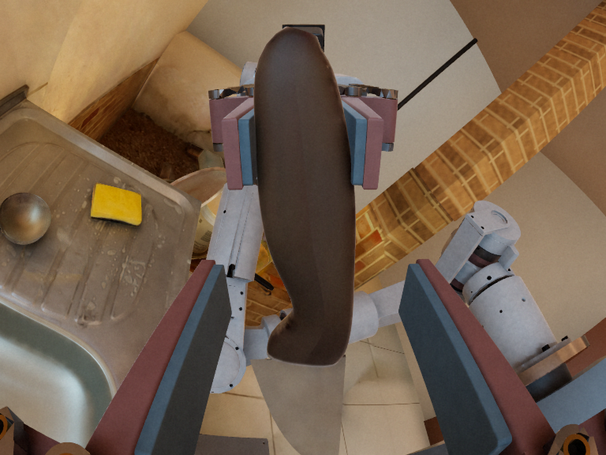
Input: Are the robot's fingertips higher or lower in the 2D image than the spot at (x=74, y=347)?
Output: The robot's fingertips are higher in the 2D image.
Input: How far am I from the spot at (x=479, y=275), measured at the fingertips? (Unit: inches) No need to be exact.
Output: Looks like 14 inches.
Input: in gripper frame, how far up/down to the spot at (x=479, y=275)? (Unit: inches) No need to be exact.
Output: In the gripper frame, the vertical correction needed to align with the spot at (x=479, y=275) is 6 inches down.
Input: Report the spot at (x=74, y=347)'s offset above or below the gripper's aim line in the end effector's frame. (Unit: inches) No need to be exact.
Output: That's 9 inches down, gripper frame.
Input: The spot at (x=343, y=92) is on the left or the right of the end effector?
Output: The answer is right.
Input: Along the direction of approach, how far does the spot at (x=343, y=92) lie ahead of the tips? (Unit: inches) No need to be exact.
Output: 3 inches along the approach axis.
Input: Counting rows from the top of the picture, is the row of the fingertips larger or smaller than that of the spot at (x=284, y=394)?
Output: The row number is smaller for the fingertips.
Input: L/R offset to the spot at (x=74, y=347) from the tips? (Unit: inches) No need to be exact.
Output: 13 inches left to line up with the spot at (x=74, y=347).
